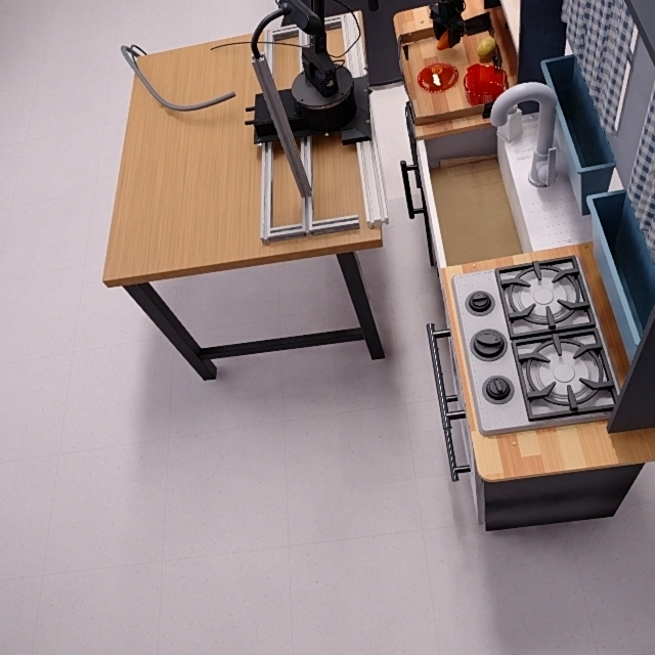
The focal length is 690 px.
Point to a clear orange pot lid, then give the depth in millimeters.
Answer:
(427,77), 1426 millimeters

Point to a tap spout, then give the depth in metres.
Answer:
(499, 113), 1.103 metres

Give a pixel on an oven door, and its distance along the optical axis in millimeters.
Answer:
(476, 484), 1218 millimeters

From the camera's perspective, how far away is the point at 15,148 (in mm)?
2452

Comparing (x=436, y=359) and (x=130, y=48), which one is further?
(x=130, y=48)

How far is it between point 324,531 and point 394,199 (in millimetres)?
959

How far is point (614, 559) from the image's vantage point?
1.409 metres

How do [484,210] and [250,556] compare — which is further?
[250,556]

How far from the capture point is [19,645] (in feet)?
5.173

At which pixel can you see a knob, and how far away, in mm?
(494, 346), 1088 mm

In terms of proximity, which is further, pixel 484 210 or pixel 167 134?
pixel 167 134

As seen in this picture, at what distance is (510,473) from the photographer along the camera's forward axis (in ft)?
3.318

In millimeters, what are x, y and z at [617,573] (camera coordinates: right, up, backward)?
(590, -500, -1395)

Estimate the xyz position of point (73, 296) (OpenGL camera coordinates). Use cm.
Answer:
(-76.3, 9.4, -205.8)

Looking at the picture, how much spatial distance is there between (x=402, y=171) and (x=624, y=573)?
0.964 meters

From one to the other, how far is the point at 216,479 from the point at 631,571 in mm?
941

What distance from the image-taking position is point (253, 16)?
2540 millimetres

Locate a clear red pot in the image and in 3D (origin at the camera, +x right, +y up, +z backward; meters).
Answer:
(479, 88), at (0.309, 0.487, -1.397)

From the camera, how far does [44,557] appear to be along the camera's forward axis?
1669 millimetres

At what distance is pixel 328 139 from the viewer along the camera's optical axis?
1432mm

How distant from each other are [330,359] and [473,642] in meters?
0.733

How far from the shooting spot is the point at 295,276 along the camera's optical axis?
6.311 ft
